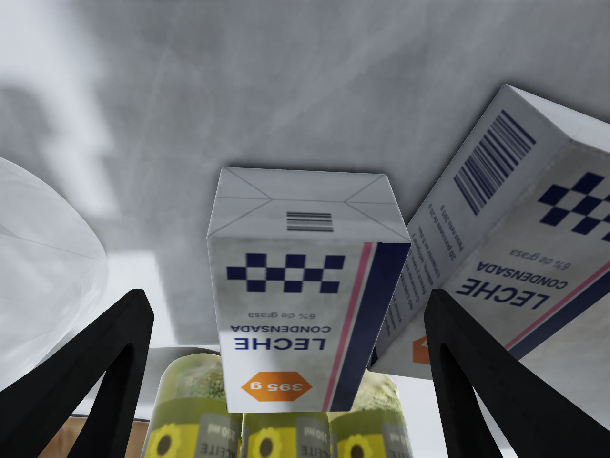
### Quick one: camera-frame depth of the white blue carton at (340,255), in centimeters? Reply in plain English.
The range from the camera to the white blue carton at (340,255) is 11.6cm.

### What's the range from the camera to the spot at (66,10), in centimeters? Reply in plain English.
The spot at (66,10) has a depth from the camera of 10.4cm.

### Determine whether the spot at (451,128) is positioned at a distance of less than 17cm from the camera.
Yep.

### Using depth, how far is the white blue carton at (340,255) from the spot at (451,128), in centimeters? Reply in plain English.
The vector from the white blue carton at (340,255) to the spot at (451,128) has a length of 6.2cm.

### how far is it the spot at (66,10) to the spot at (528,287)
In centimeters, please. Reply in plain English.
Measured in 3D, the distance from the spot at (66,10) to the spot at (528,287) is 16.5cm.

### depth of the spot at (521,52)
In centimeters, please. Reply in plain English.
Judging by eye, the spot at (521,52) is 11.7cm from the camera.

